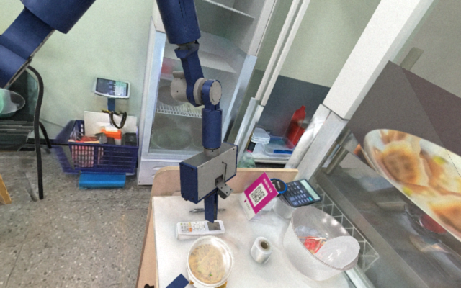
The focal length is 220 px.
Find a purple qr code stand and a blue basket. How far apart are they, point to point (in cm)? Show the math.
Purple qr code stand: pixel (265, 192), depth: about 82.2 cm
Blue basket: pixel (122, 162), depth: about 169.7 cm
Offset across the image: about 95.5 cm
Depth offset = 169.7 - 82.2 = 87.5 cm
Distance = sqrt(offset across the image^2 + depth offset^2) = sqrt(95.5^2 + 87.5^2) = 129.5 cm
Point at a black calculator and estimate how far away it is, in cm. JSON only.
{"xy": [299, 188], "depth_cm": 90.0}
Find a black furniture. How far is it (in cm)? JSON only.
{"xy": [14, 132], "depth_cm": 131.0}
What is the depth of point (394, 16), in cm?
66.7
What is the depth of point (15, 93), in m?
1.440
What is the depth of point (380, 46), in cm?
69.8
